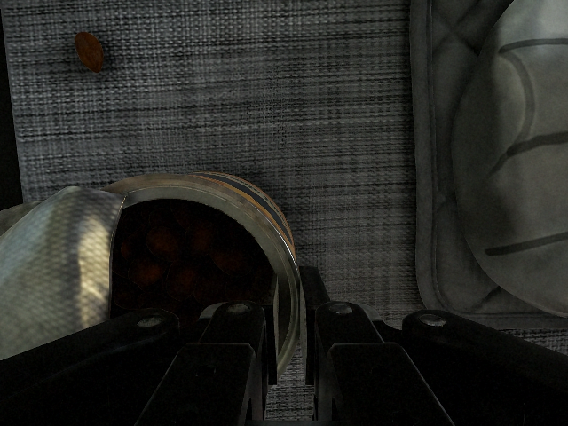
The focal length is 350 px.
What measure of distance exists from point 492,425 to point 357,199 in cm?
12.4

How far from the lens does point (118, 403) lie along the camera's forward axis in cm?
7.5

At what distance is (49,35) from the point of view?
170 mm

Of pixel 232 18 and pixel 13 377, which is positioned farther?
pixel 232 18

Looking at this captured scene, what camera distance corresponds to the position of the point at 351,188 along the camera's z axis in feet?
0.592

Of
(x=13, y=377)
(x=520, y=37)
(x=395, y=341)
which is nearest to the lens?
(x=13, y=377)

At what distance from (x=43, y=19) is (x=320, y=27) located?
0.443ft

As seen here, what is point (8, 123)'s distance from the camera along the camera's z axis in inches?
6.97

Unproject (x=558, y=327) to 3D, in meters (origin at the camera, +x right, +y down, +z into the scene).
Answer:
(0.145, 0.060, 0.183)

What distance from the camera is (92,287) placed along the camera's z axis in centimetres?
10.4

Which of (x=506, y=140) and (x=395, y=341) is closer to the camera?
(x=395, y=341)

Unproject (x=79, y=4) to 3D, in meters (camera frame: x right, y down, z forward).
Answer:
(-0.099, -0.101, 0.168)

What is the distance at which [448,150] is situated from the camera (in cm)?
16.9

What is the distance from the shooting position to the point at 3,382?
2.06 inches

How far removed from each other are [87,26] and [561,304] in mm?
239

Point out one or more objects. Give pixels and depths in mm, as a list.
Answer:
- almond (197, 231): 132 mm

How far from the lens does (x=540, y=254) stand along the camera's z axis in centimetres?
13.4

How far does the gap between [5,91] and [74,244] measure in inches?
5.18
